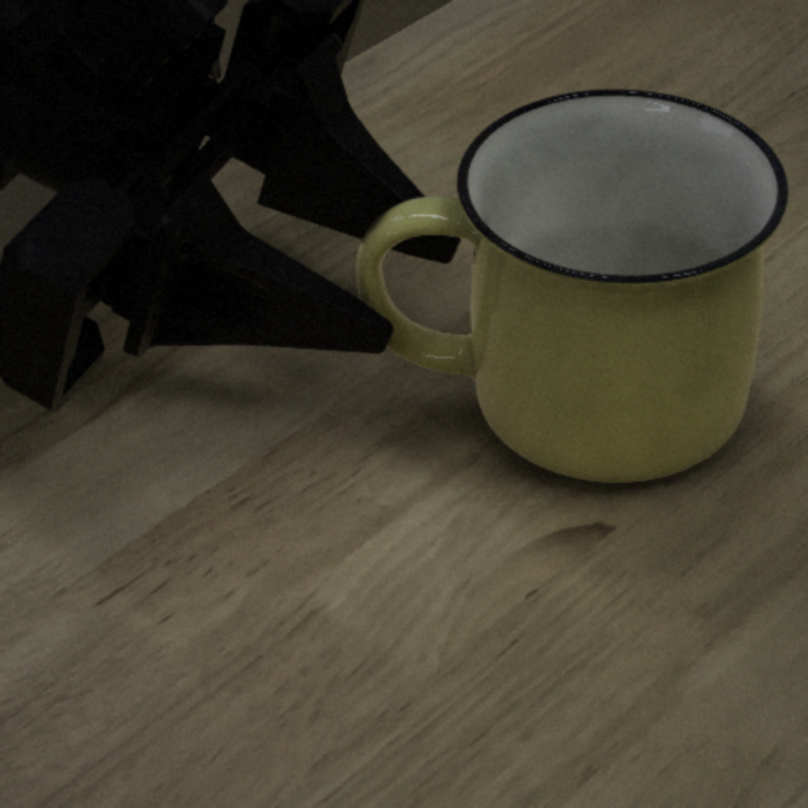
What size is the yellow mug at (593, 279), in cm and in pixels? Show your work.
Physical size ≈ 11.9 cm
Endpoints: (364, 233), (760, 314)
Apparent size = √((760 - 364)² + (314 - 233)²) = 404 px
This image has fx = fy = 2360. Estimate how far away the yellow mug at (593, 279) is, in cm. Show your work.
Depth = focal length × physical size / apparent size = 2360 × 11.9 / 404 = 69.5 cm
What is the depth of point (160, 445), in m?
0.734
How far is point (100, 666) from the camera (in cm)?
66.3
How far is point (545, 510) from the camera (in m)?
0.708
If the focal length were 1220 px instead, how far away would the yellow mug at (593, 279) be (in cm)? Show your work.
Depth = focal length × physical size / apparent size = 1220 × 11.9 / 404 = 35.9 cm
